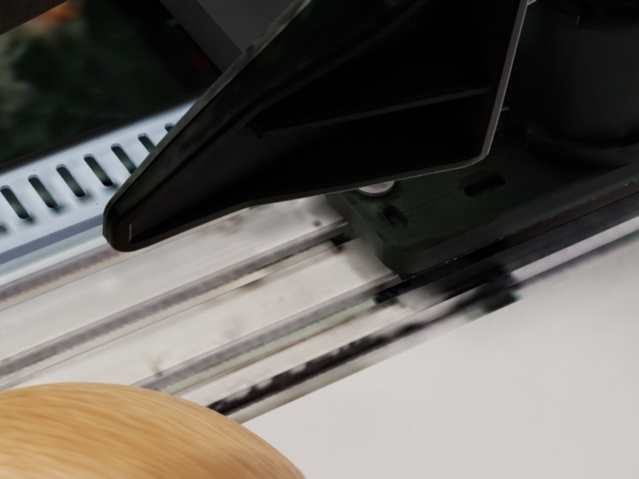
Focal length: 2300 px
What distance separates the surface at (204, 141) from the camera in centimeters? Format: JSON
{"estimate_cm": 42.9}
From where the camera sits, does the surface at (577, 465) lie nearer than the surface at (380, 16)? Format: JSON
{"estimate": false}
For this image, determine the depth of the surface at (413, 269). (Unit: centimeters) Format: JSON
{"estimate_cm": 77.0}
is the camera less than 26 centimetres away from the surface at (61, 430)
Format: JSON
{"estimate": false}
